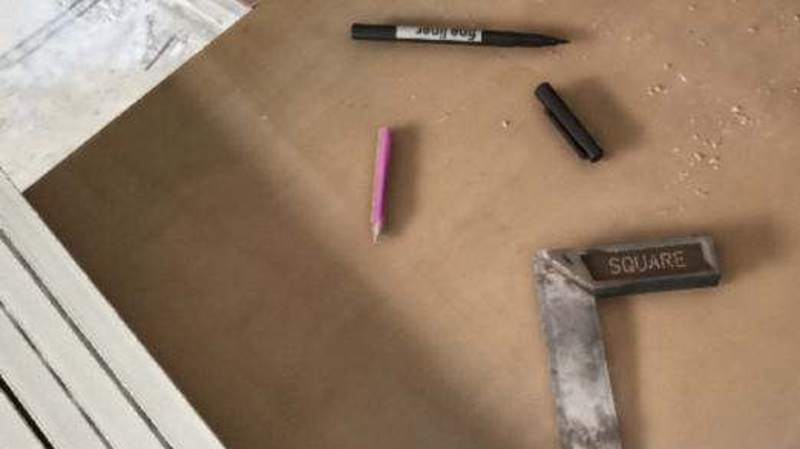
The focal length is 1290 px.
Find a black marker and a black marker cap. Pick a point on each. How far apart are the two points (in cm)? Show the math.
Black marker: pixel (419, 31), depth ≈ 82.6 cm
Black marker cap: pixel (570, 120), depth ≈ 78.8 cm
Gap across the image ≈ 11.2 cm
Depth gap = 82.6 − 78.8 = 3.8 cm
Straight-line distance = √(gap across the image² + depth gap²) = √(11.2² + 3.8²) = 11.8 cm
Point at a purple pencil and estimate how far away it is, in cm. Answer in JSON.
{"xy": [380, 184], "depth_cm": 76.6}
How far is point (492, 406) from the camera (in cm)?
69.8
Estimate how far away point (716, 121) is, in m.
0.80
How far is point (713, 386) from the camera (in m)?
0.71
